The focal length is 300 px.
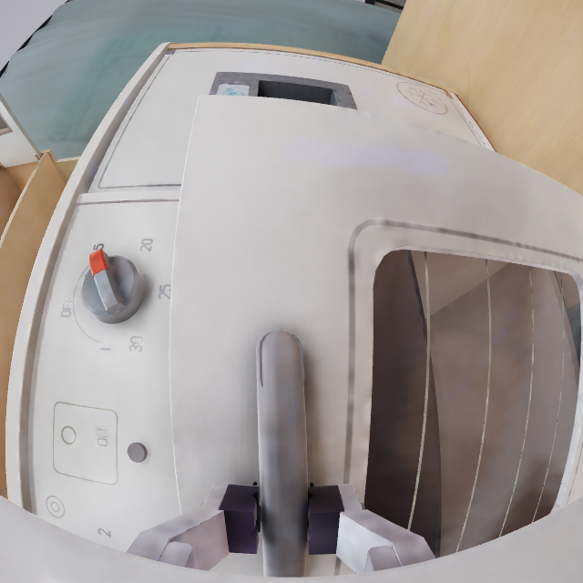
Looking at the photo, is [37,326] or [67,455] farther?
[37,326]

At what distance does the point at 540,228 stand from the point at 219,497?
0.20m

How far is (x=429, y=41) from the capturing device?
1.357ft

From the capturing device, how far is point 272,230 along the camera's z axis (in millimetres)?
106

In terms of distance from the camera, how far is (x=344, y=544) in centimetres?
6.1

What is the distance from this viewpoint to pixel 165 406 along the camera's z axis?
0.464 ft

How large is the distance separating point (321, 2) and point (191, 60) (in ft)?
4.15

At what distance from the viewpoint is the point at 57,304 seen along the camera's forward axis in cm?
15.0

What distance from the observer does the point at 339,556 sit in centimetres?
6.2

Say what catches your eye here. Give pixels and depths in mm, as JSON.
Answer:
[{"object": "stove knob", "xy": [113, 286], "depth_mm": 139}]

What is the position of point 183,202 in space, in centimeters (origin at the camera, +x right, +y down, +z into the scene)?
(-4.0, -3.3, 10.2)

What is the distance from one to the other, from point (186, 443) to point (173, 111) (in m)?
0.28

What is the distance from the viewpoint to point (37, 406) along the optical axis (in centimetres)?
12.4

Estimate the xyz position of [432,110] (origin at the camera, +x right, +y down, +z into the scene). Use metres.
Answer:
(0.188, -0.242, 0.321)

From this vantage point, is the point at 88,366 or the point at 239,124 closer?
the point at 239,124

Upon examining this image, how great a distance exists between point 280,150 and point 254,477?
4.92 inches

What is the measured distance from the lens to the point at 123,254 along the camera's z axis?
17.1 centimetres

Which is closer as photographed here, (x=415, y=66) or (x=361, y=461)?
(x=361, y=461)
